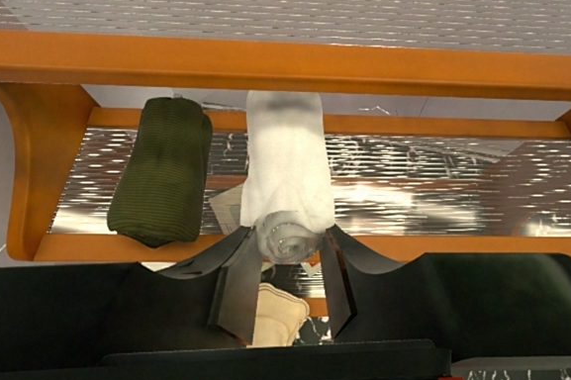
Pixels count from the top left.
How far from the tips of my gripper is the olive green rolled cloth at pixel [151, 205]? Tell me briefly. approx 82 mm
